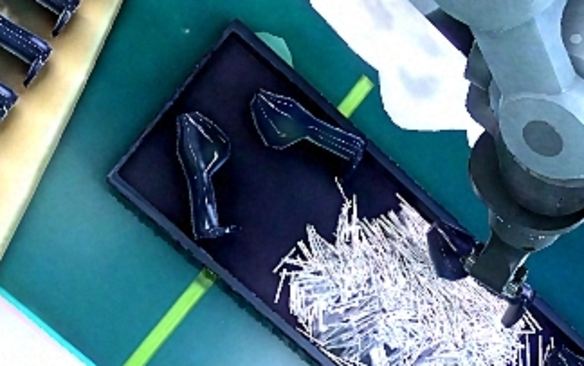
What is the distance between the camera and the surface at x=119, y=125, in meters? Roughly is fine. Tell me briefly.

Close to 1.00 m.

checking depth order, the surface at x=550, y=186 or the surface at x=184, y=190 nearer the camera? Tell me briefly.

The surface at x=550, y=186 is nearer.

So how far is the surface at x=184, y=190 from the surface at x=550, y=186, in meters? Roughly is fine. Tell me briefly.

Close to 0.32 m.

